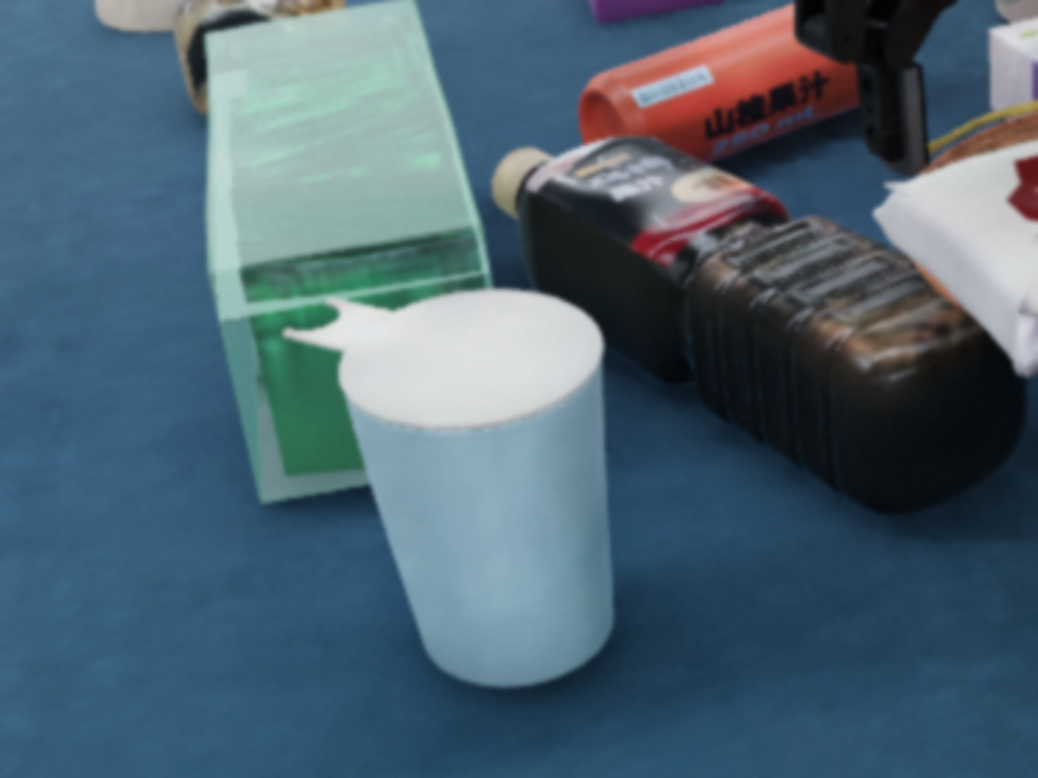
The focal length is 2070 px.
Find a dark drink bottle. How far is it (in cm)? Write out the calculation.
Location: (650, 270)
Endpoints: (710, 410), (828, 221)
Apparent size = √((828 − 710)² + (410 − 221)²) = 223 px
Real size ≈ 7.9 cm
Distance from the camera = focal length × real size / apparent size = 2070 × 7.9 / 223 = 73.3 cm
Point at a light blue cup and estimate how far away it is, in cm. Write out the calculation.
Location: (471, 535)
Endpoints: (392, 549), (606, 518)
Apparent size = √((606 − 392)² + (549 − 518)²) = 216 px
Real size ≈ 6.6 cm
Distance from the camera = focal length × real size / apparent size = 2070 × 6.6 / 216 = 63.2 cm
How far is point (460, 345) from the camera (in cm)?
62.6
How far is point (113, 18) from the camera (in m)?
1.235
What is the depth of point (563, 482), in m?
0.610
